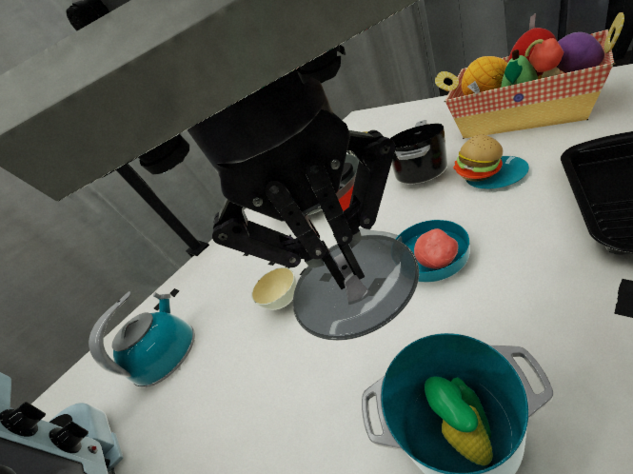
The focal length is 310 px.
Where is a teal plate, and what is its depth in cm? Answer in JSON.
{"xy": [504, 177], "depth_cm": 54.0}
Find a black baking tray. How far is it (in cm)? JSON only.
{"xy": [610, 189], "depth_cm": 43.4}
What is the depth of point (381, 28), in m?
1.591
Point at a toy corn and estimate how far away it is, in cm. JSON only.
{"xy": [460, 413], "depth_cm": 26.7}
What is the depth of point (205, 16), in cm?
6.9
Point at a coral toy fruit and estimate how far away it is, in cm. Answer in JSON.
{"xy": [545, 59], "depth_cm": 53.0}
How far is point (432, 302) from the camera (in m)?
0.417
